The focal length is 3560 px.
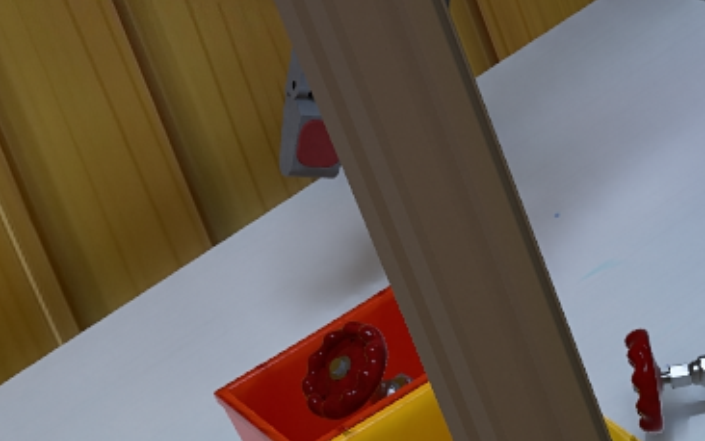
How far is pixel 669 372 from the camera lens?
6.863 ft

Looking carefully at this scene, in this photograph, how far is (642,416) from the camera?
208.5cm

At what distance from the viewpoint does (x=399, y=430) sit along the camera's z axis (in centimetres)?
206.9

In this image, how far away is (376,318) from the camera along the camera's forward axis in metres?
2.19

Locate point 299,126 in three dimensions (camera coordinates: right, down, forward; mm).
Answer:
(-33, -60, 2249)

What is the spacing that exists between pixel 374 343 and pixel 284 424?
0.11m

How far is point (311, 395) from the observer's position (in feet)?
6.93

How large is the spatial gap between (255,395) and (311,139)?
186mm

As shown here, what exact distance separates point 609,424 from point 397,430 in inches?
5.52

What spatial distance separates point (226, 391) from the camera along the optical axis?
214.9 cm

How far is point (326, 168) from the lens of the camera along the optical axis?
2.27 metres

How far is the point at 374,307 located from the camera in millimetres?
2182

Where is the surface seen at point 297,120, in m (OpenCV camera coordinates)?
(-0.035, -0.063, 2.251)

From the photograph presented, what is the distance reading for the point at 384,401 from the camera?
207.5 cm

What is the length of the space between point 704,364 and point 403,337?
206 mm

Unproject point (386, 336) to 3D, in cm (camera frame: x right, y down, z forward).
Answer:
(2.1, 7.1, 219.1)
